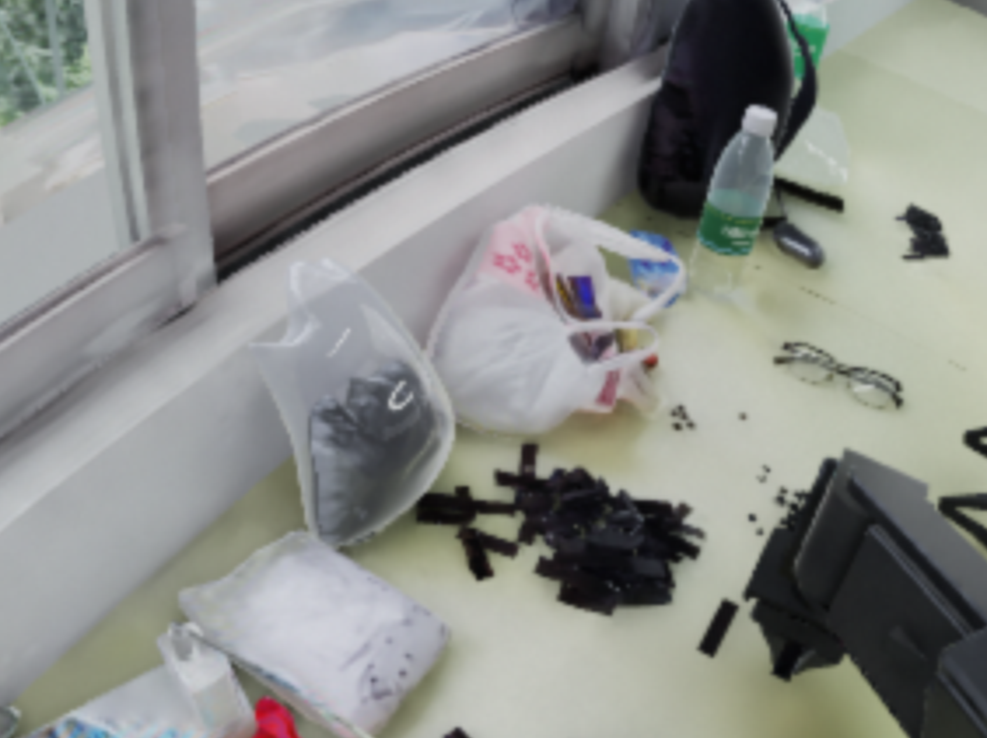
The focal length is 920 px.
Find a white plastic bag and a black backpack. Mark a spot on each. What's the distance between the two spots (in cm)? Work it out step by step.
White plastic bag: at (491, 337), depth ≈ 80.4 cm
Black backpack: at (705, 89), depth ≈ 102.5 cm
Difference across the image ≈ 41.0 cm
Depth difference = 102.5 − 80.4 = 22.1 cm
Distance = √(difference across the image² + depth difference²) = √(41.0² + 22.1²) = 46.6 cm
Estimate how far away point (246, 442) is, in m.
0.70
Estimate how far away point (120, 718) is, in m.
0.55
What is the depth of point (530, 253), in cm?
84.8
